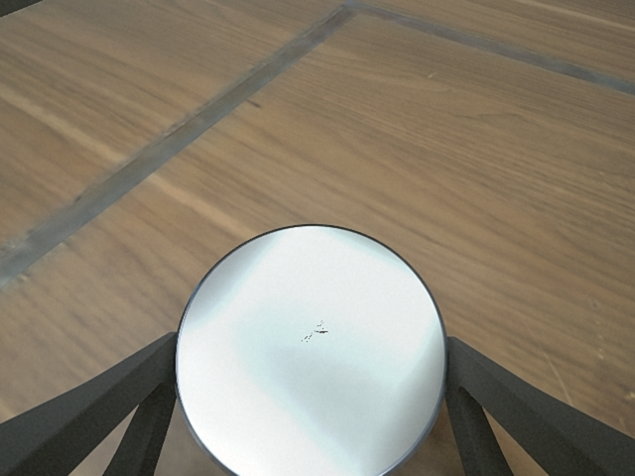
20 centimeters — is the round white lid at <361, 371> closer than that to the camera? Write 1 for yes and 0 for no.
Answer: 1
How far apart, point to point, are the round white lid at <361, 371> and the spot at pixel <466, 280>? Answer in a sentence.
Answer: The distance is about 8.4 centimeters.
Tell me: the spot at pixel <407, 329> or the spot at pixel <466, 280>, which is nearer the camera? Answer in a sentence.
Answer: It looks like the spot at pixel <407, 329> is nearer.
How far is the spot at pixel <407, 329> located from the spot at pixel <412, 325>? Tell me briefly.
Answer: Just about 0.2 centimeters.
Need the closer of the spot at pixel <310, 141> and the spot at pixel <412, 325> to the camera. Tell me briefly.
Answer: The spot at pixel <412, 325>.
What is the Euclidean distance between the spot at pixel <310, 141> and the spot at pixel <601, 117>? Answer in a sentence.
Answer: They're about 19.2 centimeters apart.
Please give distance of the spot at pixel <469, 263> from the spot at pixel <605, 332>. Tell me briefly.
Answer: Close to 6.0 centimeters.
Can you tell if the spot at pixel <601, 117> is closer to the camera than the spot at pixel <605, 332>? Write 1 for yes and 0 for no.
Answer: 0
